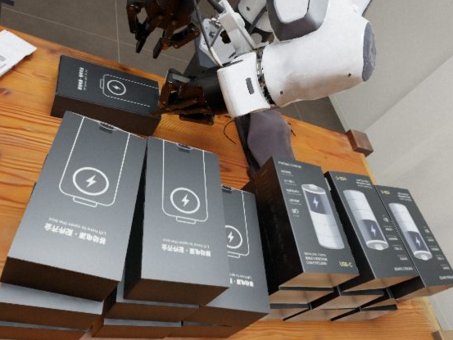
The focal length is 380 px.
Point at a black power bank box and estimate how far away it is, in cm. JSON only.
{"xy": [405, 213], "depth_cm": 66.4}
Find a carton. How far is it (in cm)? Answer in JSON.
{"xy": [58, 305], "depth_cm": 36.9}
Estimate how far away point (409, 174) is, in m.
2.21
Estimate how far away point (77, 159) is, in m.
0.40
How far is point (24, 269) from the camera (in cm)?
33.4
